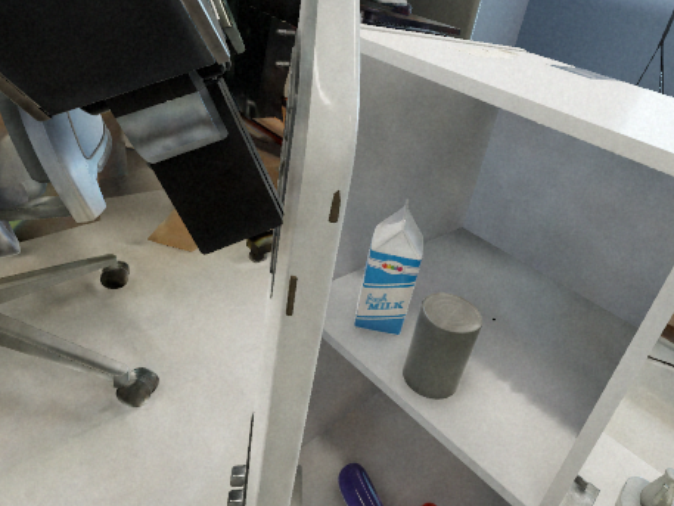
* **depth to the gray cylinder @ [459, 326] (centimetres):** 30
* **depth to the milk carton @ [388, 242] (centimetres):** 34
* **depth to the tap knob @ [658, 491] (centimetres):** 41
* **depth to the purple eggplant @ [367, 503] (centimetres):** 49
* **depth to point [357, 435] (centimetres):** 58
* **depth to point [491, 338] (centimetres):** 39
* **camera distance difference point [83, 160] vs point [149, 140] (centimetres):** 67
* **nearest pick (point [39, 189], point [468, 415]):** point [468, 415]
